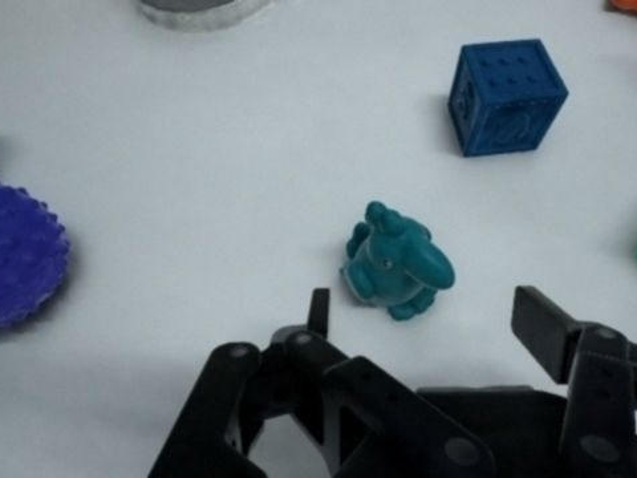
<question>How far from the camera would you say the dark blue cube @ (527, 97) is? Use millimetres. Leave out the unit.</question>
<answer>228</answer>
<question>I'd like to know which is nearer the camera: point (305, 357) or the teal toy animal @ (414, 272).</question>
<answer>point (305, 357)</answer>
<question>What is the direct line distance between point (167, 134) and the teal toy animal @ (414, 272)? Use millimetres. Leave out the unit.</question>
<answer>236</answer>
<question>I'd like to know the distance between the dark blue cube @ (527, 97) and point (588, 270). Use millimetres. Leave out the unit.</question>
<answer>114</answer>
